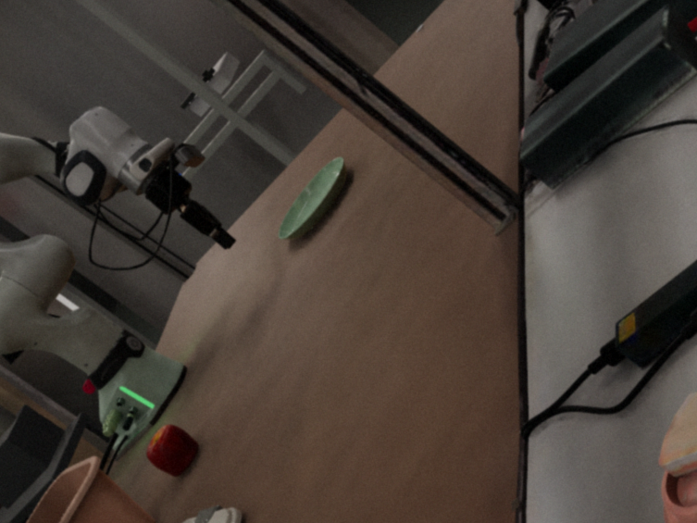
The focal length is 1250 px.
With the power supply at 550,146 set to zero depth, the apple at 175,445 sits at 52 cm.
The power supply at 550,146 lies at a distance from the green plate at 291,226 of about 104 cm.
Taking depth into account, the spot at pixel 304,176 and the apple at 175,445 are 88 cm apart.
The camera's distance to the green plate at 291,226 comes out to 245 cm.
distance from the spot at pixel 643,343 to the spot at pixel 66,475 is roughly 124 cm
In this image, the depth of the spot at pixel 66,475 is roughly 204 cm.
